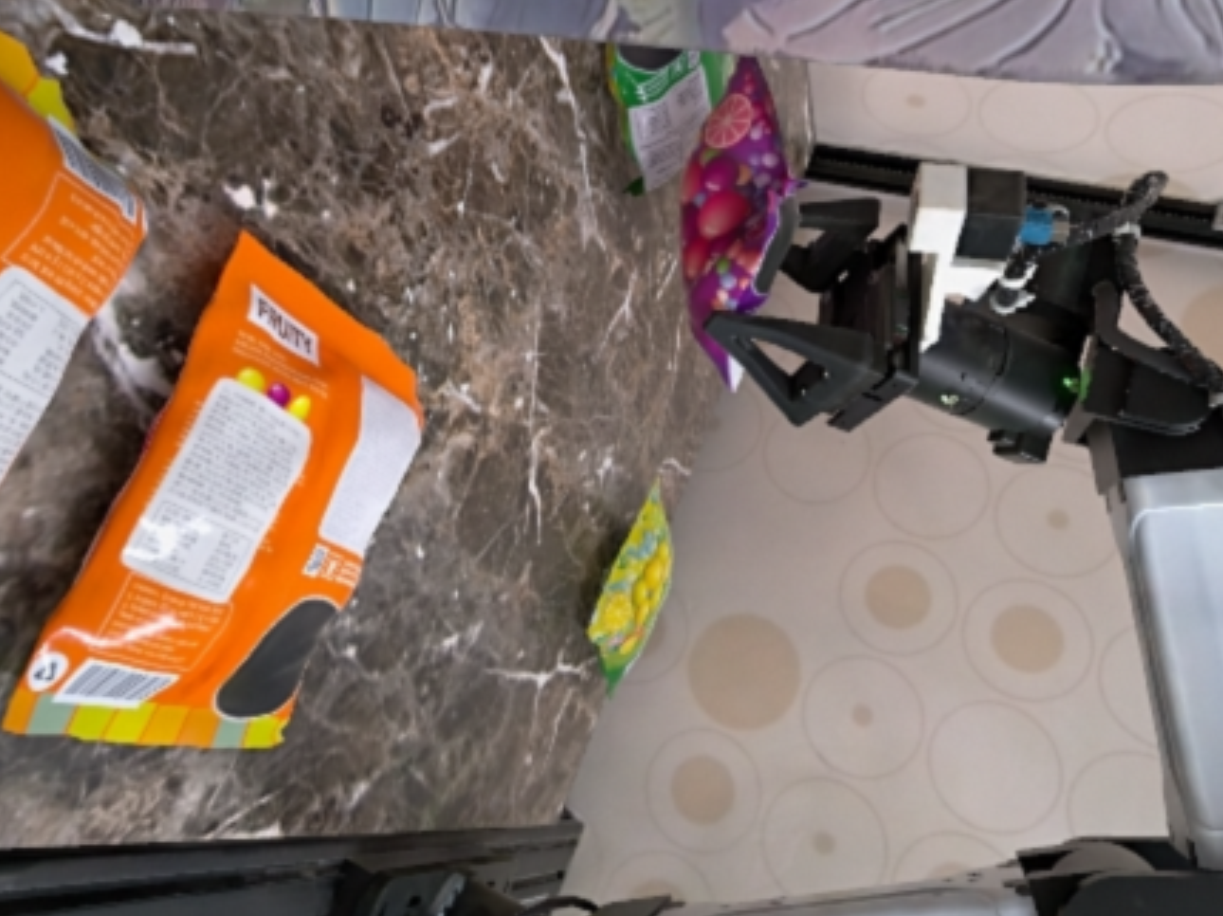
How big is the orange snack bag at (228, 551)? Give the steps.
Actual size ~ 15.9 cm
Edges: (134, 742), (346, 314)
Size in the image = sqrt((346 - 134)**2 + (742 - 314)**2) = 478 px
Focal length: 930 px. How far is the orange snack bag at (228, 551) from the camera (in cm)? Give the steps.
Distance from the camera = focal length * actual size / size in the image = 930 * 15.9 / 478 = 30.9 cm
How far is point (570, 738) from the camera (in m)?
0.762
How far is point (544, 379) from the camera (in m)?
0.553
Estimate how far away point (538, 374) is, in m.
0.545
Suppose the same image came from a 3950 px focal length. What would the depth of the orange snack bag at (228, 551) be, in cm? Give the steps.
Distance from the camera = focal length * actual size / size in the image = 3950 * 15.9 / 478 = 131.4 cm
